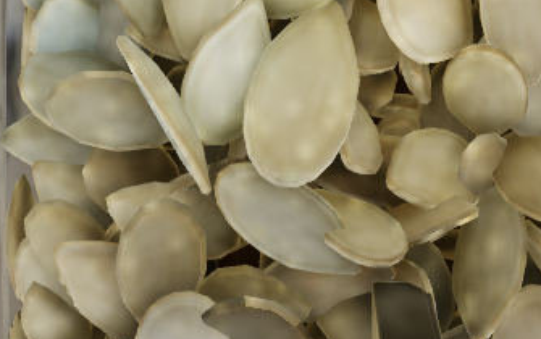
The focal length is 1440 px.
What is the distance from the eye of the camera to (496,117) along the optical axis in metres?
0.17

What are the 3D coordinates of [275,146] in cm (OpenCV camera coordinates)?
(0.1, -0.3, 15.8)

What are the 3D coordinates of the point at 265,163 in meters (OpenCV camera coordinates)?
(-0.001, -0.001, 0.157)

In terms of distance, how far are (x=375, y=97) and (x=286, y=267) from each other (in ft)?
0.08

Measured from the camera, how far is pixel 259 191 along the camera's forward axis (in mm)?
160

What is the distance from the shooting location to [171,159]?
17.9 cm

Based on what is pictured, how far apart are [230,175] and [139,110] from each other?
0.01 meters

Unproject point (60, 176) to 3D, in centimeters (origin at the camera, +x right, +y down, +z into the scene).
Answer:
(-2.5, 0.1, 17.4)

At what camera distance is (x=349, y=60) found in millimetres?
162

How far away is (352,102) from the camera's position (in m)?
0.16

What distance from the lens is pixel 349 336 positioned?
0.17 m

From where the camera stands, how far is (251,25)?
0.523 ft

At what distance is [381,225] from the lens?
0.17m

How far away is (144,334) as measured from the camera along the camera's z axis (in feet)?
0.53

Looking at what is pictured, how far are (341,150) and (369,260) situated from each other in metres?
0.01

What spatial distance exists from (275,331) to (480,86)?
37mm

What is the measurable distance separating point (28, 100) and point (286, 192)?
34 mm
